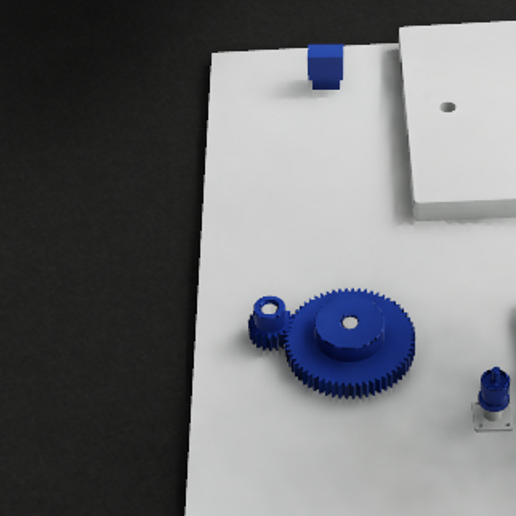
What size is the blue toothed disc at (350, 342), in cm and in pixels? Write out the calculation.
Physical span ≈ 6.1 cm
Opposite edges: (285, 342), (414, 342)
Span in pixels = 414 - 285 = 129 px
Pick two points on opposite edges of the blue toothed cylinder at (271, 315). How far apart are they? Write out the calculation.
Physical span ≈ 2.5 cm
Opposite edges: (262, 346), (278, 297)
Span in pixels = sqrt((278 - 262)^2 + (346 - 297)^2) = 52 px
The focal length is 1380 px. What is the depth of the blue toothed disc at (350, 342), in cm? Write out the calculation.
Depth = focal length * physical span / span in pixels = 1380 * 6.1 / 129 = 65.3 cm
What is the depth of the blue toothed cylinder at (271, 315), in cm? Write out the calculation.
Depth = focal length * physical span / span in pixels = 1380 * 2.5 / 52 = 66.3 cm
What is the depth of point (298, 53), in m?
0.83
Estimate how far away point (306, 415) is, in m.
0.65
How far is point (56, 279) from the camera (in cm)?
73.7
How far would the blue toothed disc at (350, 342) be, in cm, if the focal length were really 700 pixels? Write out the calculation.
Depth = focal length * physical span / span in pixels = 700 * 6.1 / 129 = 33.1 cm
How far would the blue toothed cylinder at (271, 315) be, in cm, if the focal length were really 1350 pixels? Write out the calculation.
Depth = focal length * physical span / span in pixels = 1350 * 2.5 / 52 = 64.9 cm
